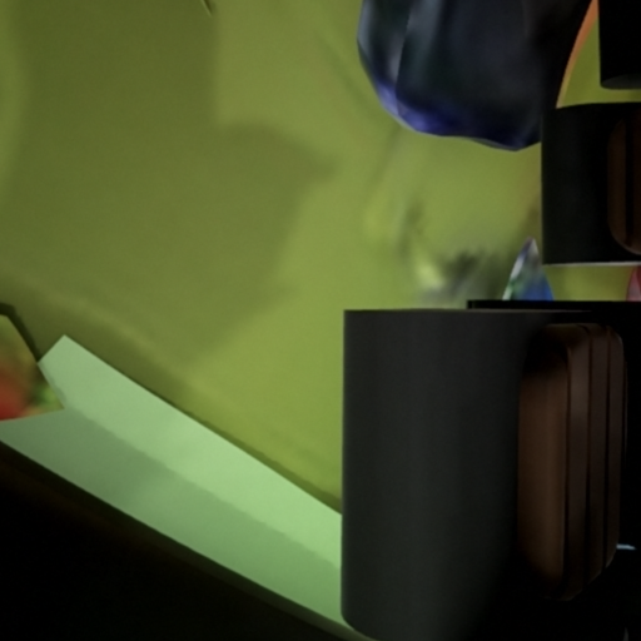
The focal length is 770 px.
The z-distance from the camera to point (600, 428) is 5 centimeters.
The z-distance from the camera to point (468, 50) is 10 centimeters.
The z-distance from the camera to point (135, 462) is 14 centimeters.
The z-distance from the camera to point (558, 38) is 11 centimeters.
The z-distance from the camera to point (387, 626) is 4 centimeters.
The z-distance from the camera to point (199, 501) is 15 centimeters.
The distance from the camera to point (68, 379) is 13 centimeters.
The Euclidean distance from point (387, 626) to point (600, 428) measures 2 centimeters.
